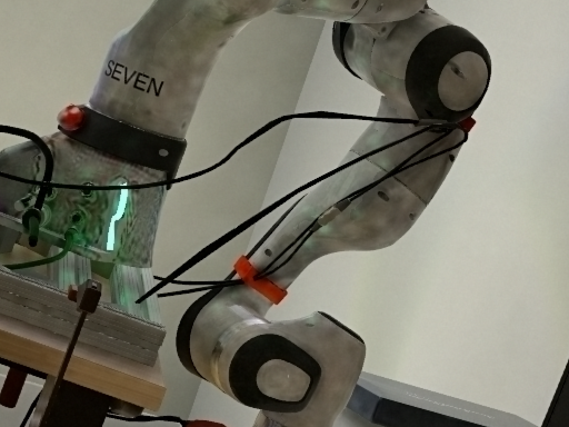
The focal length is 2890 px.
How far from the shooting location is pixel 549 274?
4.25 m

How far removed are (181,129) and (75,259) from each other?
21.5 centimetres

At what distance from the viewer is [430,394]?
12.361 ft

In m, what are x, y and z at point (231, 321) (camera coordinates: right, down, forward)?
(-0.060, 0.123, 3.288)

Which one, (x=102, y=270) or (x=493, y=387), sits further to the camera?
(x=493, y=387)

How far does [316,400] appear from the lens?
10.813 ft

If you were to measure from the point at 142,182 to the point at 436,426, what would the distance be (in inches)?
26.69

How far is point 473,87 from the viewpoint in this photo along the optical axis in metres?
3.18

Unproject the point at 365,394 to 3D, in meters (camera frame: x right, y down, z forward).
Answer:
(0.099, 0.222, 3.554)

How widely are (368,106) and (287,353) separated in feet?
6.40

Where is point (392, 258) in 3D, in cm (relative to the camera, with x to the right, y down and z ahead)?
(18.2, 7.6, 484.4)

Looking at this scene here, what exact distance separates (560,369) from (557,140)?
40.7 centimetres

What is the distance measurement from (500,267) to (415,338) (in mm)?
292

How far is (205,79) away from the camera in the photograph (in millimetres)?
3045

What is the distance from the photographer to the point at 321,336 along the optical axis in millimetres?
3288

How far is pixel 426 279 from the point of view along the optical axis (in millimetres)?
4682

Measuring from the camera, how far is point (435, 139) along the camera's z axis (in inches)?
126.14

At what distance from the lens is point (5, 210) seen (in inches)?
118.90

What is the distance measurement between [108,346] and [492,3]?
6.659 ft
